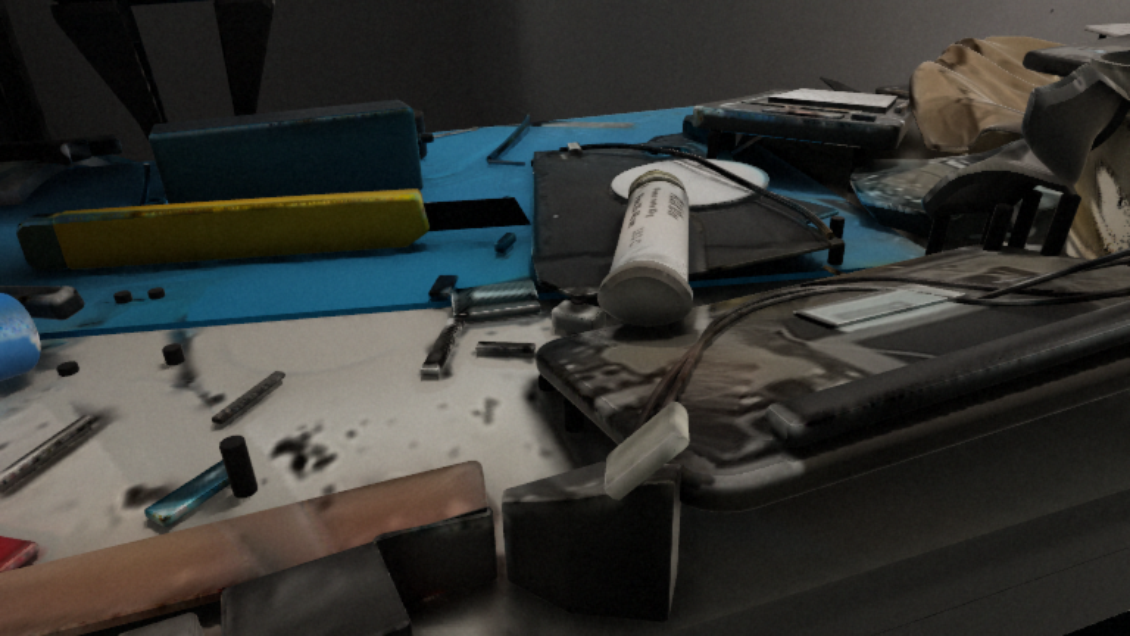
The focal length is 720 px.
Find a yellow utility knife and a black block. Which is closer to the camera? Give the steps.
Yellow utility knife: pixel (96, 230), depth ≈ 22.3 cm
Black block: pixel (565, 561), depth ≈ 10.1 cm
Compare the depths: 10.1 < 22.3
Closer to the camera: black block
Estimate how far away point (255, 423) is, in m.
0.153
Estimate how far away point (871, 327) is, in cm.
15.0
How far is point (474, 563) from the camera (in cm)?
10.8
